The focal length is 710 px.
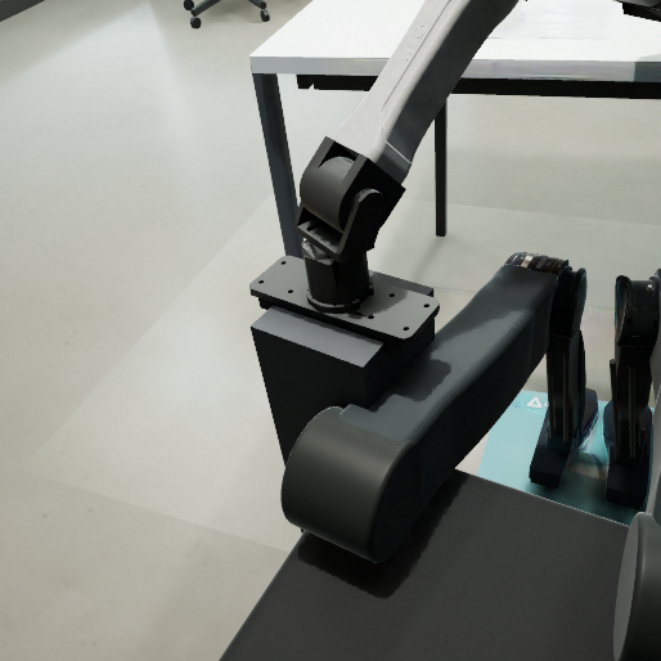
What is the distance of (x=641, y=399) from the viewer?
1016mm

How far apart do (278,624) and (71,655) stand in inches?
26.07

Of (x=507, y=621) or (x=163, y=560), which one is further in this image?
(x=163, y=560)

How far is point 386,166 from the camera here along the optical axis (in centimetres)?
65.0

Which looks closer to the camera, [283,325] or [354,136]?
[354,136]

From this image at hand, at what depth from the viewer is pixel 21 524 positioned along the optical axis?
138.6 centimetres

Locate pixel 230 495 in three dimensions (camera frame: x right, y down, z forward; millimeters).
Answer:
(-196, 326, 1379)

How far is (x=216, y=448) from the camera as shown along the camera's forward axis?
4.864ft

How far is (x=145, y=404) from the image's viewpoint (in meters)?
1.614

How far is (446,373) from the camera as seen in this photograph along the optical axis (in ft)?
2.455

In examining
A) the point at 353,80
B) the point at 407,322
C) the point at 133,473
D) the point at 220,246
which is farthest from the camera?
the point at 220,246

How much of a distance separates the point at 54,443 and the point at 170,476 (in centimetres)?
30.5

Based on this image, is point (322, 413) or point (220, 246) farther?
point (220, 246)

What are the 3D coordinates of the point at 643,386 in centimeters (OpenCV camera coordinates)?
(43.5, 7.8, 98.0)

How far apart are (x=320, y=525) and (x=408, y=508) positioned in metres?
0.095

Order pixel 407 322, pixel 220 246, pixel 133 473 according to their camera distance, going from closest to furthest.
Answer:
pixel 407 322 < pixel 133 473 < pixel 220 246

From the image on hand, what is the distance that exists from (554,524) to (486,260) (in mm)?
1242

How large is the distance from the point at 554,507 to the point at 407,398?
203 millimetres

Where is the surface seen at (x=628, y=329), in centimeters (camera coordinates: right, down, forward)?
(36.7, 0.0, 87.3)

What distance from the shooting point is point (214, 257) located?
6.770 ft

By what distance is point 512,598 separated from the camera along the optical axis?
670mm

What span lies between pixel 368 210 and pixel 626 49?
50.4 cm

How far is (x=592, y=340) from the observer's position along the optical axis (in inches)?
63.22
